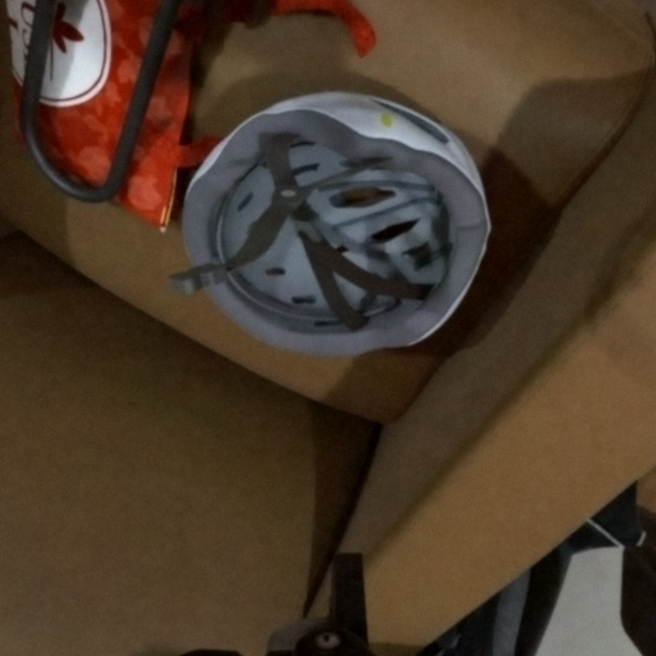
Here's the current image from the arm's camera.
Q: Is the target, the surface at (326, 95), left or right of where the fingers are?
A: left
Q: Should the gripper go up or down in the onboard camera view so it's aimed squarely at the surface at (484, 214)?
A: Up, as the camera sees it.
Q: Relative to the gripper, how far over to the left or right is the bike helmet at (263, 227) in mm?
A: Looks like 84 millimetres left.
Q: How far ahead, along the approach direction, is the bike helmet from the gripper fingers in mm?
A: 231 millimetres.
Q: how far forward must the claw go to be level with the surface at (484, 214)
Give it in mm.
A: Approx. 330 millimetres.
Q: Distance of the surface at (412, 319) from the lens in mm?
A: It's about 519 millimetres away.
